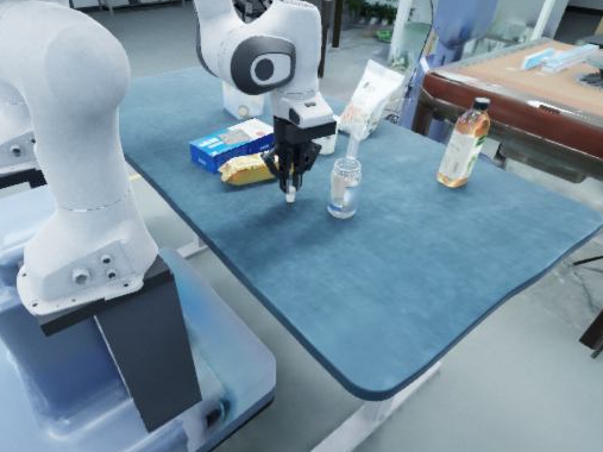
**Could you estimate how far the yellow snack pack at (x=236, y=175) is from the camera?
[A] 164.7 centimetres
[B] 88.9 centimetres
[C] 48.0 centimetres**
[B] 88.9 centimetres

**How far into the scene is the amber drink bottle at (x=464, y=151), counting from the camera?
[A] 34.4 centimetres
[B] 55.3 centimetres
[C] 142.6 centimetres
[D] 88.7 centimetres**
[D] 88.7 centimetres

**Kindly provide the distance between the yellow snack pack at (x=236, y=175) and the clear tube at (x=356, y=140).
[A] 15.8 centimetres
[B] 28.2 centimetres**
[B] 28.2 centimetres

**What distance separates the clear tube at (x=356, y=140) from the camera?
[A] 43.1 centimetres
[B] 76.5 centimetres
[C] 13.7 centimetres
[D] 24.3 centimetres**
[B] 76.5 centimetres

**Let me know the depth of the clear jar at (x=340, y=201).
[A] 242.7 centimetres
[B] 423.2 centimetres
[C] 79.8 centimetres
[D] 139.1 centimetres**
[C] 79.8 centimetres

